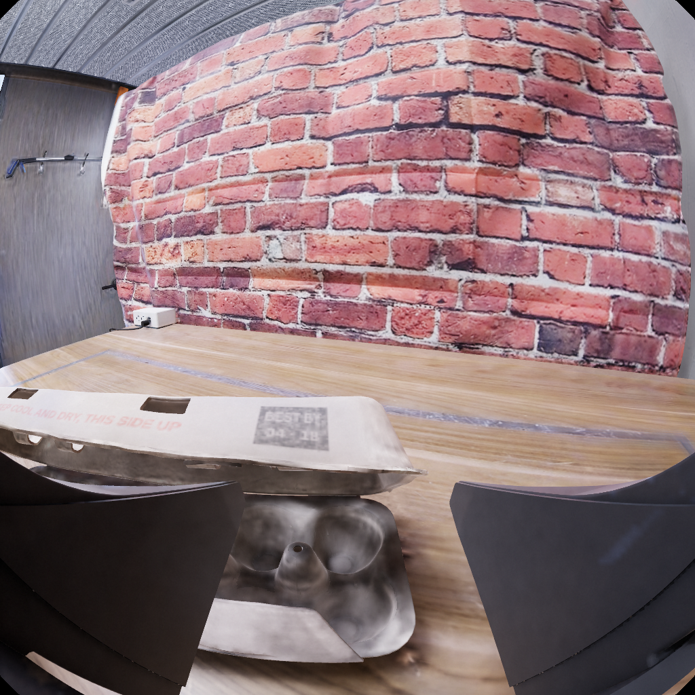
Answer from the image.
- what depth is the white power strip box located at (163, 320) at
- The depth is 82.5 cm.
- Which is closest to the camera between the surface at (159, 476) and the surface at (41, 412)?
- The nearer one is the surface at (41, 412).
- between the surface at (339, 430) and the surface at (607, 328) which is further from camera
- The surface at (607, 328), it's more distant.
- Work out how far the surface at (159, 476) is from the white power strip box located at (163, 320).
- Estimated: 76.7 cm.
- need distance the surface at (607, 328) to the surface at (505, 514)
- Just about 59.7 cm.
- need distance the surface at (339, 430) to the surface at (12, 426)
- The distance is about 14.3 cm.
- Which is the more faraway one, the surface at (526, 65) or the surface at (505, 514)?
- The surface at (526, 65) is the farther one.
